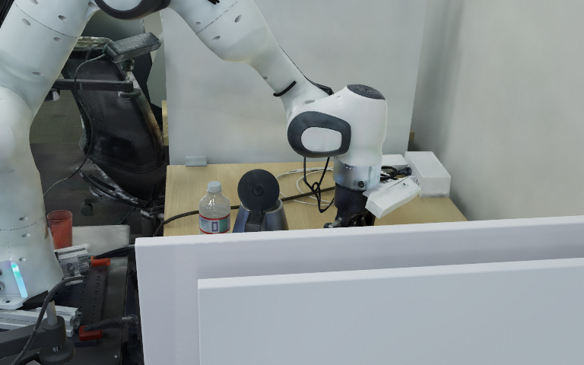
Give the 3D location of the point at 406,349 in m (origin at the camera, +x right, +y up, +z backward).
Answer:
(0.095, -0.139, -0.520)

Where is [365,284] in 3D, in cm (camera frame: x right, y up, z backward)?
(5.7, -7.8, -48.3)

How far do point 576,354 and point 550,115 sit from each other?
0.897 m

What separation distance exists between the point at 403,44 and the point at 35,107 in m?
1.029

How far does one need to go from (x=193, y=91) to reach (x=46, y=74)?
2.389 ft

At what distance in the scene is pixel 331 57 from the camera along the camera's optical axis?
5.679ft

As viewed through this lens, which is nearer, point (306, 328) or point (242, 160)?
point (306, 328)

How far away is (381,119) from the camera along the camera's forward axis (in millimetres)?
1088

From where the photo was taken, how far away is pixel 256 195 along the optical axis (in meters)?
1.133

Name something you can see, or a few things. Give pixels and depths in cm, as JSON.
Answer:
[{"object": "clear water bottle", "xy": [211, 217], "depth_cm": 122.8}, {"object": "red cup", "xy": [57, 225], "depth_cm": 136.2}, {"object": "white power strip box", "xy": [434, 187], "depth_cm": 163.6}]

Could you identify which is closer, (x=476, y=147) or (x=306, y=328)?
(x=306, y=328)

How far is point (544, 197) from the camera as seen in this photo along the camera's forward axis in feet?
4.515

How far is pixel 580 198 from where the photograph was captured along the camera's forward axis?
1.250 metres

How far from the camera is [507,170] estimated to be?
1534 millimetres

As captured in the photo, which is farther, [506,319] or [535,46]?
[535,46]

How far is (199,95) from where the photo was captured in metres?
1.733

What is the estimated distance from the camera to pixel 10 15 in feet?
3.206

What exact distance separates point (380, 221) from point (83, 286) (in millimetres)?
695
